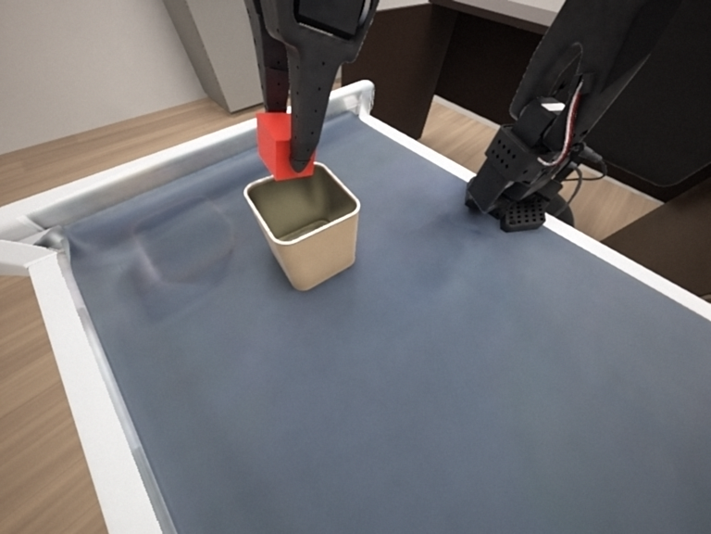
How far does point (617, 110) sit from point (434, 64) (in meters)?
1.149

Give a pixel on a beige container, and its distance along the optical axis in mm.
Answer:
(320, 209), 243 mm

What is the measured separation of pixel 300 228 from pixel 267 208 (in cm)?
5.2

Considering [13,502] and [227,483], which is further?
[13,502]

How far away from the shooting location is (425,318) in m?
0.208

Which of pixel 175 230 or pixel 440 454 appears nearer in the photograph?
pixel 440 454

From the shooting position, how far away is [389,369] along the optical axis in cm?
18.3

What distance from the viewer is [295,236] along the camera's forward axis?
9.61 inches

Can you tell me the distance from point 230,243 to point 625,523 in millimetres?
392

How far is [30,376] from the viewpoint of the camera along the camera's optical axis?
768 millimetres

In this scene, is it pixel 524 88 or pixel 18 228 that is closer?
pixel 524 88

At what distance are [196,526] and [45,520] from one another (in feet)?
3.485

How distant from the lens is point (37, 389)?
750mm

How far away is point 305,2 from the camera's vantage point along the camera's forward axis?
8.2 centimetres

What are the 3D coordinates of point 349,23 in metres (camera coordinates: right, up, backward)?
(-0.003, 0.109, -0.095)

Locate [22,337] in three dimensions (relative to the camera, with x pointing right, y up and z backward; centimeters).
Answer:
(-130.3, -27.7, -83.0)

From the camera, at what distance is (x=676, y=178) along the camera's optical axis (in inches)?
20.06

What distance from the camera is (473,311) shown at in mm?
215
